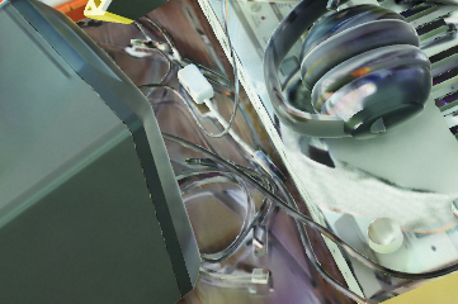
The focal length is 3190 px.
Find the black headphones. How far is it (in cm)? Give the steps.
Location: (378, 61)
Endpoints: (269, 99), (416, 32)
Size in the image = √((416 - 269)² + (99 - 32)²) = 162 px
True size ≈ 13.8 cm
Distance from the camera = focal length × true size / size in the image = 3190 × 13.8 / 162 = 271.7 cm
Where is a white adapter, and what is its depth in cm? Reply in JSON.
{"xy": [194, 82], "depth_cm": 283.2}
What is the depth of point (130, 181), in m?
2.544
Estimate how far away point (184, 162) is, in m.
2.804
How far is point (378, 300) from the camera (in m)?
2.630
